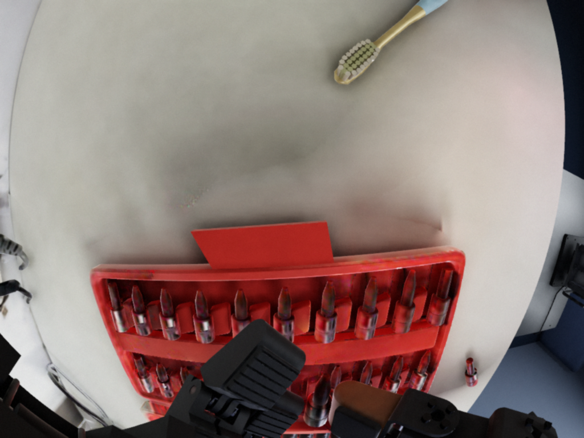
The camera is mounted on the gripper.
Question: I'm trying to tell which is farther from the camera, the point at (334, 404) or the bit socket at (396, 380). Answer in a sentence.
Answer: The bit socket at (396, 380) is the more distant one.

Question: Is the point at (251, 400) nearer to the point the photo was taken from than the point at (290, 269)?
Answer: yes

Question: How far apart, point to point, are the point at (251, 400) and the bit socket at (396, 380)? [m] No need to be exact. Tell me briefly.
Answer: Around 0.12 m, point to point.

Question: Check whether the distance from the camera to the point at (279, 224) exceeds 0.09 m.
Answer: yes

Question: Could you figure out which of the point at (555, 245) and the point at (304, 342) is farther away? Tell me briefly.
Answer: The point at (555, 245).

Question: how far away is the point at (185, 288) from the camera in this shot
[m] No need to be exact. Tell me briefly.
Answer: Depth: 0.14 m.

Question: How far apart, point to point, are the point at (185, 288) and the point at (279, 224)? [m] No need to be exact. Tell me briefly.
Answer: Around 0.07 m.

